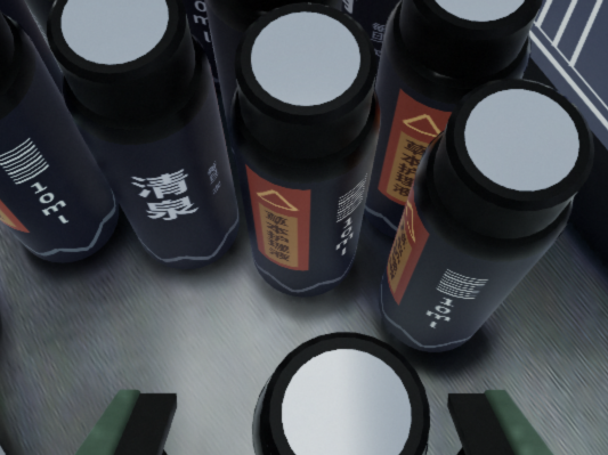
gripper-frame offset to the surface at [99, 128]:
Left 0.045 meters, up 0.062 meters, forward 0.014 meters
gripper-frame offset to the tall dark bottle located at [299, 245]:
Left 0.003 meters, up 0.029 meters, forward 0.042 meters
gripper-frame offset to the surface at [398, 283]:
Right 0.023 meters, up 0.018 meters, forward 0.044 meters
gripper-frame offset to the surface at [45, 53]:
Left 0.078 meters, up 0.075 meters, forward 0.085 meters
